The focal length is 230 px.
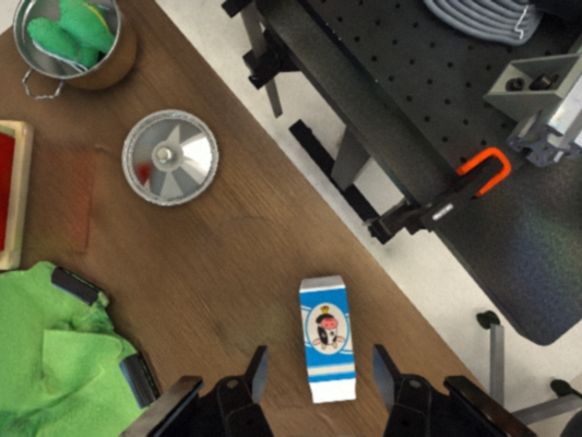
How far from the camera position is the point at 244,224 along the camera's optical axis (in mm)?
236

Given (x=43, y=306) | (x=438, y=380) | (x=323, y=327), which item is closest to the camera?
(x=323, y=327)

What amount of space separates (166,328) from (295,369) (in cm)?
13.5

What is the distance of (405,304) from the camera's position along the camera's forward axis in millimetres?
215

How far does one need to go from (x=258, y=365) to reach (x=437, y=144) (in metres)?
0.23

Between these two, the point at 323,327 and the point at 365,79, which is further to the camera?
the point at 365,79

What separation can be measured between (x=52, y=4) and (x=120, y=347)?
0.34 meters

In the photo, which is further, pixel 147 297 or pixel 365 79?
pixel 147 297

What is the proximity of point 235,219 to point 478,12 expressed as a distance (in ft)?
0.97

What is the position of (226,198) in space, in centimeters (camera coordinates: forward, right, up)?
(23.9, -6.3, 2.0)

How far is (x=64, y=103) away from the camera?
0.861 feet

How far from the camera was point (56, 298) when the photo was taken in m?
0.25

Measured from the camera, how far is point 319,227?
8.96 inches

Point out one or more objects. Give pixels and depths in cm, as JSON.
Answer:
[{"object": "milk carton", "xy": [319, 346], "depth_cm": 18.5}, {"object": "steel pot lid", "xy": [170, 144], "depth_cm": 24.0}, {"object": "green plush toy", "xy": [91, 26], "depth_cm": 22.7}]

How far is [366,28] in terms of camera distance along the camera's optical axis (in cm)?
21.2

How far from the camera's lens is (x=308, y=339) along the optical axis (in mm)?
186

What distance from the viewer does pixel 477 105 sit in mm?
197

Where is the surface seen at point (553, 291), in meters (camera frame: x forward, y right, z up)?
(0.195, 0.253, -0.070)
